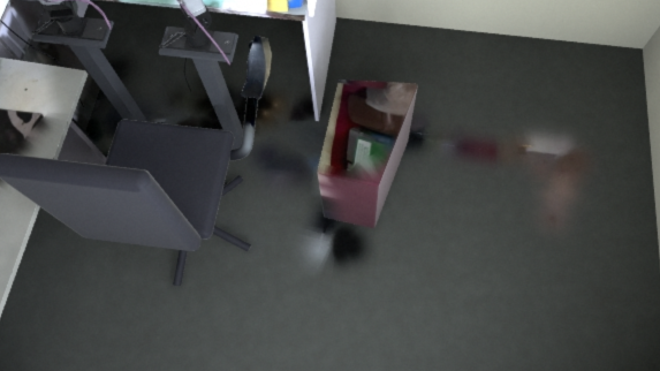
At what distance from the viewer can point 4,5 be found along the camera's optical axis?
1931mm

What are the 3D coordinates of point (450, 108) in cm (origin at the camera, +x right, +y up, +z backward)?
(53.1, 33.6, -257.5)

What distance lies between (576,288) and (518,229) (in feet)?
1.006

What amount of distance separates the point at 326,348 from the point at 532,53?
1.593m

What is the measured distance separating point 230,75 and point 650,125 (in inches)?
72.75

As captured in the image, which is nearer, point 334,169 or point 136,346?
point 334,169

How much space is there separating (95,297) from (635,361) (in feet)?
6.674

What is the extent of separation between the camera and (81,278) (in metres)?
2.360

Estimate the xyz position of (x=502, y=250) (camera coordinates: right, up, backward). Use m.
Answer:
(0.683, -0.257, -2.328)

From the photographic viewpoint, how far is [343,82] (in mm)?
2112

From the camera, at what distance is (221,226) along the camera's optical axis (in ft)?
7.924

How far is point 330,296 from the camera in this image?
2.290 metres

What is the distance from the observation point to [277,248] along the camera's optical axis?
93.35 inches

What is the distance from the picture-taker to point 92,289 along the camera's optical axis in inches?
92.15

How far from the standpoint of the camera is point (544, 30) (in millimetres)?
2643

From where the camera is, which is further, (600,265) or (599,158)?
(599,158)

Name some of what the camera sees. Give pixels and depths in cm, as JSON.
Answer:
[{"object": "office chair", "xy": [149, 182], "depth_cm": 140.6}]

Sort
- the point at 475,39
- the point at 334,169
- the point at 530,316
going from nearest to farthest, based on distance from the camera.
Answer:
the point at 334,169, the point at 530,316, the point at 475,39
